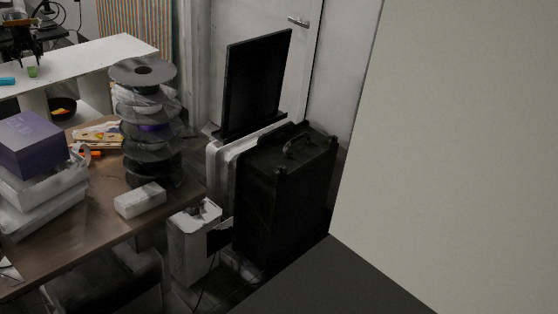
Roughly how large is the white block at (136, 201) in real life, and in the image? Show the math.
Physical size ≈ 16.3 cm
Edges: (115, 211), (164, 190)
Size in pixels = sqrt((164 - 115)^2 + (211 - 190)^2) = 53 px
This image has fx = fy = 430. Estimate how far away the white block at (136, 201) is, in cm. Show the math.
Depth = focal length * physical size / size in pixels = 430 * 16.3 / 53 = 132.2 cm
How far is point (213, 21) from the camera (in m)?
2.702
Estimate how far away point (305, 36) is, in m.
2.217
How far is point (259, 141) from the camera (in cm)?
197.9
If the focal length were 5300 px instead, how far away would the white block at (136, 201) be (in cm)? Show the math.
Depth = focal length * physical size / size in pixels = 5300 * 16.3 / 53 = 1630.0 cm
